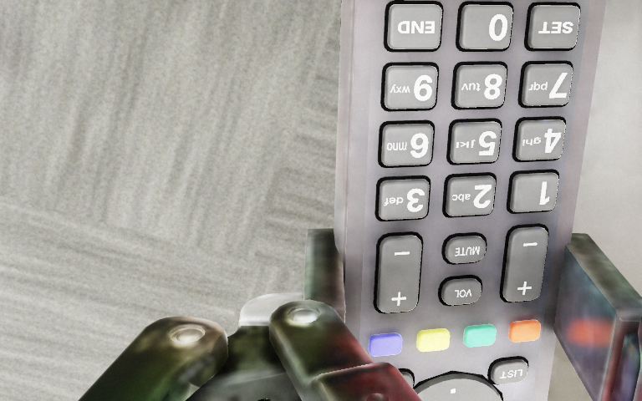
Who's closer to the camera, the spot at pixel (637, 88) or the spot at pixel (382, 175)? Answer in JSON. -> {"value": "spot at pixel (382, 175)"}
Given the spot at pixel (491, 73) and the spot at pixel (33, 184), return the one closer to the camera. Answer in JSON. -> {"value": "spot at pixel (491, 73)"}
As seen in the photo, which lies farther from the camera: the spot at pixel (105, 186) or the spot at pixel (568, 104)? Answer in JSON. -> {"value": "spot at pixel (105, 186)"}
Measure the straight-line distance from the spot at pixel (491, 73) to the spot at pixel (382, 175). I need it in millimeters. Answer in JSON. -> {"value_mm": 28}
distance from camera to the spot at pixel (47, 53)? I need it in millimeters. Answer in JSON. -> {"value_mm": 1006}
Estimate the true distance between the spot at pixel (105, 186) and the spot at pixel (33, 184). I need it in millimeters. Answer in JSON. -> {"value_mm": 101}
